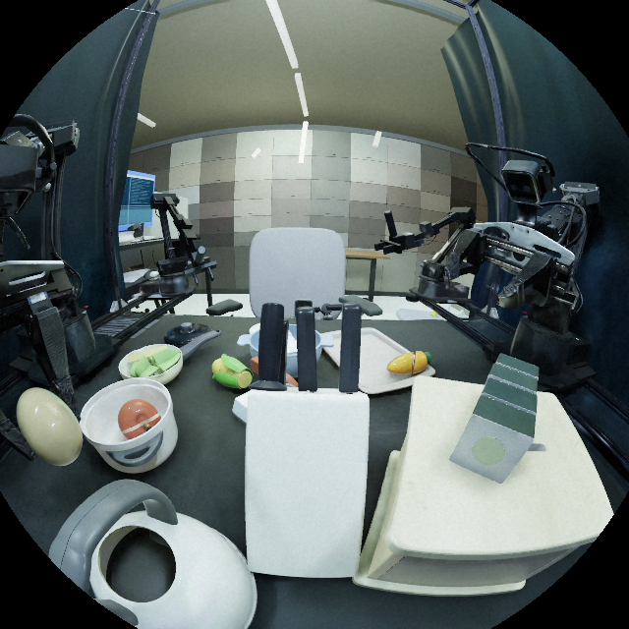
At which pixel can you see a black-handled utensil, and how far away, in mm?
[267, 334], 147 mm

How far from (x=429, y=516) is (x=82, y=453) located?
1.158 ft

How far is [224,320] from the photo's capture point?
60.9cm

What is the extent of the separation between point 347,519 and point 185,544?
9.8 cm

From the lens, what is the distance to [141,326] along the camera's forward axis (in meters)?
0.53

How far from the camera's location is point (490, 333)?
565 mm

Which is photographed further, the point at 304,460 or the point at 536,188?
the point at 536,188

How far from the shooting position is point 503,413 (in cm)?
9.2

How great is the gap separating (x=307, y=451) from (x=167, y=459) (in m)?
0.20

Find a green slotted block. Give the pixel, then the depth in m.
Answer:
[489,452], 0.089 m

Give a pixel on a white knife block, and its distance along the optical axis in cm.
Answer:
[304, 491], 11.6 cm

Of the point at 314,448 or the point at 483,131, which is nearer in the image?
the point at 314,448

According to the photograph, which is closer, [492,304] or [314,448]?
[314,448]

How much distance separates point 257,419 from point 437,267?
2.710 ft

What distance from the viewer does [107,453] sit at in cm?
14.7

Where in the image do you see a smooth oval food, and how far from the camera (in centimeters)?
(58, 429), 7.3 centimeters

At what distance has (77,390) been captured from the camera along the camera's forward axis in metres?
0.27

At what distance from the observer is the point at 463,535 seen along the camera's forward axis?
6.4cm

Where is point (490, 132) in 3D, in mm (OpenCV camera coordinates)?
(624, -644, 549)

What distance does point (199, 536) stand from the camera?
0.10m

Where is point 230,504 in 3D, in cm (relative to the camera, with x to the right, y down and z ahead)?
(-7.6, 17.3, 17.0)
